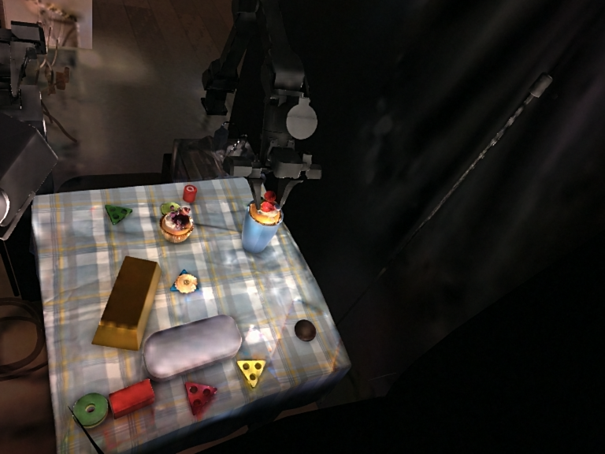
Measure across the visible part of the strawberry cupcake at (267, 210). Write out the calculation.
Actual size ~ 5.6 cm
Endpoints: (254, 220), (277, 203)
Size in pixels = sqrt((277 - 254)**2 + (220 - 203)**2) = 29 px
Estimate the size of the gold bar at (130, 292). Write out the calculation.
Actual size ~ 15.8 cm
Endpoints: (114, 347), (141, 258)
Size in pixels = sqrt((141 - 114)**2 + (347 - 258)**2) = 93 px
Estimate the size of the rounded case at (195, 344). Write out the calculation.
Actual size ~ 16.0 cm
Endpoints: (144, 362), (238, 330)
Size in pixels = sqrt((238 - 144)**2 + (362 - 330)**2) = 99 px
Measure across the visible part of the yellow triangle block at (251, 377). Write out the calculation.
Actual size ~ 4.7 cm
Endpoints: (251, 361), (252, 388)
Size in pixels = sqrt((252 - 251)**2 + (388 - 361)**2) = 27 px
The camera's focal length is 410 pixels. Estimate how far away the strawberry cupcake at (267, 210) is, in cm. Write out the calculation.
Depth = focal length * actual size / size in pixels = 410 * 5.6 / 29 = 79.2 cm
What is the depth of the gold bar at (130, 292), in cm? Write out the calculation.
Depth = focal length * actual size / size in pixels = 410 * 15.8 / 93 = 69.7 cm
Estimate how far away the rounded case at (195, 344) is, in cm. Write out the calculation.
Depth = focal length * actual size / size in pixels = 410 * 16.0 / 99 = 66.3 cm
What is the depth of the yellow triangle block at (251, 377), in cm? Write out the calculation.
Depth = focal length * actual size / size in pixels = 410 * 4.7 / 27 = 71.4 cm
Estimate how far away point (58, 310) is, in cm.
68.2
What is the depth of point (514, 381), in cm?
43.3
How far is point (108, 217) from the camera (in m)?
0.83
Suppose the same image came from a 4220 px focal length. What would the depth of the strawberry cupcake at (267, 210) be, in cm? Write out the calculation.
Depth = focal length * actual size / size in pixels = 4220 * 5.6 / 29 = 814.9 cm
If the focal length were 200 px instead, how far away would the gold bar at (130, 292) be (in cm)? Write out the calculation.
Depth = focal length * actual size / size in pixels = 200 * 15.8 / 93 = 34.0 cm
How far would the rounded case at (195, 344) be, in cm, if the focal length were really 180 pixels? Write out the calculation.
Depth = focal length * actual size / size in pixels = 180 * 16.0 / 99 = 29.1 cm
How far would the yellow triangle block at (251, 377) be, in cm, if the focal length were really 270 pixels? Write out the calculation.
Depth = focal length * actual size / size in pixels = 270 * 4.7 / 27 = 47.0 cm
